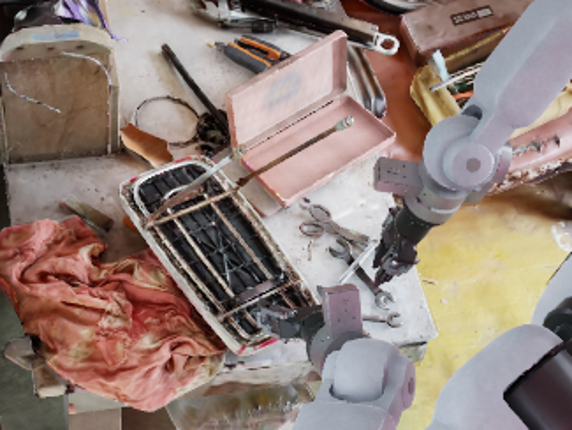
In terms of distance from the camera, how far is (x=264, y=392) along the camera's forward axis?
207.5 centimetres

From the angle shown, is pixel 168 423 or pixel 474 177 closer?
pixel 474 177

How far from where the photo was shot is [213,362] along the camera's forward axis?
6.214 feet

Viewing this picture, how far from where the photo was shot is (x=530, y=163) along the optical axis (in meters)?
2.665

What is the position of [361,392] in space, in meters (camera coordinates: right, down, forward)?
(0.081, 0.191, 1.439)

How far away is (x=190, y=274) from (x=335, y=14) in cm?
63.4

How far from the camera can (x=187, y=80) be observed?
221.2 centimetres

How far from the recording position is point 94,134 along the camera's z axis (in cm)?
206.6

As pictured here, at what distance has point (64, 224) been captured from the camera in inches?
78.89

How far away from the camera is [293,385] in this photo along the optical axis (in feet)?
6.869

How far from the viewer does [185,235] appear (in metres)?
1.955

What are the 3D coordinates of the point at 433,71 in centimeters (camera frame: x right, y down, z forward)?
(29.1, -28.3, 262.2)

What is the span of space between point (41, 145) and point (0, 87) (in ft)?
0.504

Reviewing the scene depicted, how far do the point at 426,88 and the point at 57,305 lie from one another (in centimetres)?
97.5

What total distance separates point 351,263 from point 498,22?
0.870m

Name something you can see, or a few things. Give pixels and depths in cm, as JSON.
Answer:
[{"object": "orange rag", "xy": [124, 330], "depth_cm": 188.5}, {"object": "metal bike rack", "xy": [231, 266], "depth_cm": 195.4}]

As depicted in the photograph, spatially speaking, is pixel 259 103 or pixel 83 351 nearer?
pixel 83 351

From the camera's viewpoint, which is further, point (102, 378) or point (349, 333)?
point (102, 378)
